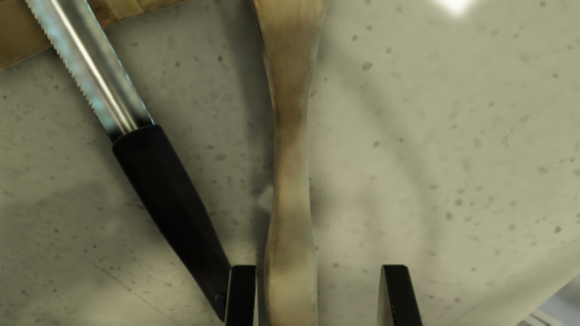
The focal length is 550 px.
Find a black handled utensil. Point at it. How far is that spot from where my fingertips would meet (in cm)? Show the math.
Where the fingertips would meet: at (319, 292), depth ≈ 14.9 cm
Black handled utensil: at (110, 94), depth ≈ 20.8 cm
Forward = object depth − fingertip depth = 20.8 − 14.9 = 5.9 cm
Right of the fingertips ≈ -7.6 cm
Down from the fingertips ≈ -6.1 cm
Straight-line distance = √(forward² + right² + down²) = √(5.9² + (-7.6)² + (-6.1)²) = 11.4 cm
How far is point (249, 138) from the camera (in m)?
0.23
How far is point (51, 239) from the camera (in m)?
0.26
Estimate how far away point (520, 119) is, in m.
0.23
